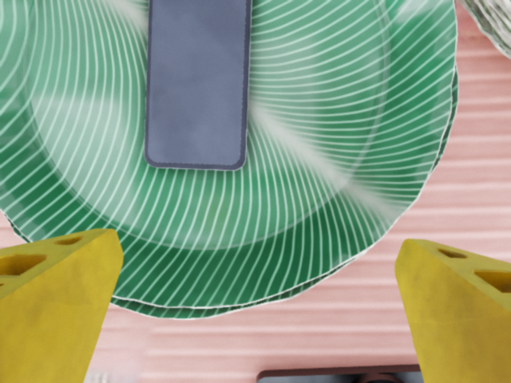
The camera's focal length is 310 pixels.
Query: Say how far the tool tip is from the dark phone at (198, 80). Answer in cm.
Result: Approximately 14.9 centimeters.
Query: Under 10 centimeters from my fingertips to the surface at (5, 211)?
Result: No
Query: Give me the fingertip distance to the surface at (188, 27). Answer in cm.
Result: The gap is 17.4 centimeters.
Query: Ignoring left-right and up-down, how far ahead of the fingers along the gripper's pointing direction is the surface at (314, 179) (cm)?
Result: 11.2 centimeters in the pointing direction.
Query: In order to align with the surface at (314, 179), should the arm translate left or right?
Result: Should be right.
